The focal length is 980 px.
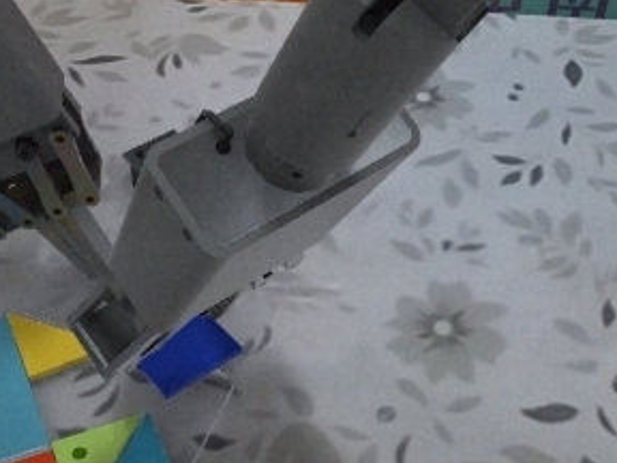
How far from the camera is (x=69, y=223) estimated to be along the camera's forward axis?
543mm

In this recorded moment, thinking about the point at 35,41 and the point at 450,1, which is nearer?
the point at 450,1

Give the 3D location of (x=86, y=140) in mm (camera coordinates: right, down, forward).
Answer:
(-121, -49, 533)

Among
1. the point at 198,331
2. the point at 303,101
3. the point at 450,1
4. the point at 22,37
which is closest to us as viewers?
the point at 450,1

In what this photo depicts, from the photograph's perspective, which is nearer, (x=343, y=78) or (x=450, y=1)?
(x=450, y=1)

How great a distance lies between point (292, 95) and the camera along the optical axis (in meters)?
0.284

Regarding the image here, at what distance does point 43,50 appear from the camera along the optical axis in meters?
0.487

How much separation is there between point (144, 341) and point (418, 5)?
21.3 centimetres

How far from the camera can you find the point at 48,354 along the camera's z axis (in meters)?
0.531

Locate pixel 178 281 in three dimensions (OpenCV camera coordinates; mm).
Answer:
(-45, 18, 339)

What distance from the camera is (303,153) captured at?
299 millimetres

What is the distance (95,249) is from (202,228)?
0.265m

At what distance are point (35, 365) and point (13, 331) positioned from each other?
30 mm

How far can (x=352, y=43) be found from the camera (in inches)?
9.95

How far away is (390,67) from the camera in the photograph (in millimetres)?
255

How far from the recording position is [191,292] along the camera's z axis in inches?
13.47

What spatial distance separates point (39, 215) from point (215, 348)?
125 millimetres
